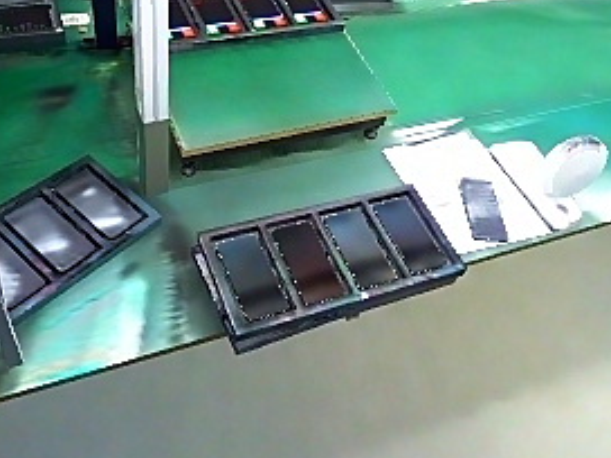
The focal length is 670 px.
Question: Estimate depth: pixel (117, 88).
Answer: 1.40 meters

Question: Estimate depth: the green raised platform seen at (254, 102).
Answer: 1.30 meters

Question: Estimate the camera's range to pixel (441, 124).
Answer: 1.49 meters

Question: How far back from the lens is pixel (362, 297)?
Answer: 1.10 meters

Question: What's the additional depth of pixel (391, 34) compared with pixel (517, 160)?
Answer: 0.24 meters

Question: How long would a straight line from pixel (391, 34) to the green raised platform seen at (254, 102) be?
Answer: 0.54 meters

